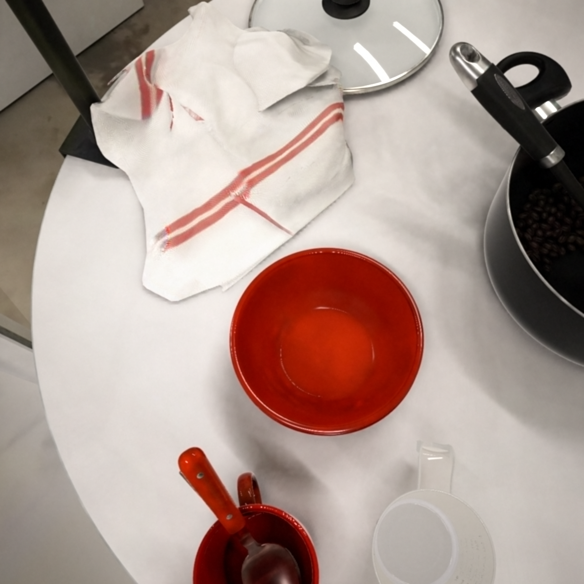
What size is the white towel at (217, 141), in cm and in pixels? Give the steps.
Real span ≈ 28.6 cm
Edge pixels: (142, 206), (329, 47)
Span in the image = √((329 − 142)² + (206 − 47)²) = 245 px
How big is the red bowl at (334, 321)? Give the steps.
Real span ≈ 16.2 cm
Edge pixels: (229, 340), (423, 340)
Span in the image = 423 − 229 = 194 px
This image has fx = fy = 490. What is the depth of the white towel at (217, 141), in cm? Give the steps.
Distance = focal length × real span / span in the image = 490 × 28.6 / 245 = 57.2 cm
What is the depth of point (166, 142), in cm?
56.9
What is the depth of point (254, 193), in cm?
53.2
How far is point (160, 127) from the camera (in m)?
0.573
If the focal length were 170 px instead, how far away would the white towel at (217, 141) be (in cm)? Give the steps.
Distance = focal length × real span / span in the image = 170 × 28.6 / 245 = 19.8 cm
